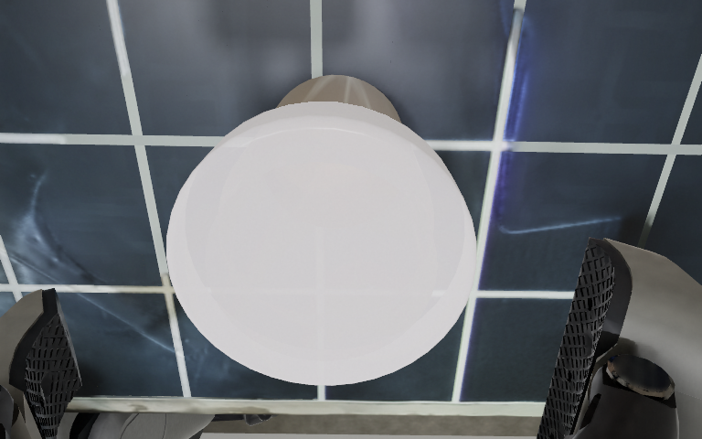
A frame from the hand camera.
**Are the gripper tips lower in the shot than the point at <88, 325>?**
no

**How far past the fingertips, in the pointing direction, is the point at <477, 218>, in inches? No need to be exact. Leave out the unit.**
5

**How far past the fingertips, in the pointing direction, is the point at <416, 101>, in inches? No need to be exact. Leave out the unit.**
5

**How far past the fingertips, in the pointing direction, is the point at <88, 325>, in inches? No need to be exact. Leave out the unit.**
5

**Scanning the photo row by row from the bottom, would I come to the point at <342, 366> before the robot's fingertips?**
yes

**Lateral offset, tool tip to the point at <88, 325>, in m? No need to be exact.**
0.17 left

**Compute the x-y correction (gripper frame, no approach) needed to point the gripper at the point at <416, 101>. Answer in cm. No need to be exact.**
4 right, 2 up

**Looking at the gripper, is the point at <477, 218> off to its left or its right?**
right

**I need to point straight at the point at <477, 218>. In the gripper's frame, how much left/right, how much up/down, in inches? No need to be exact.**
3 right, 2 down

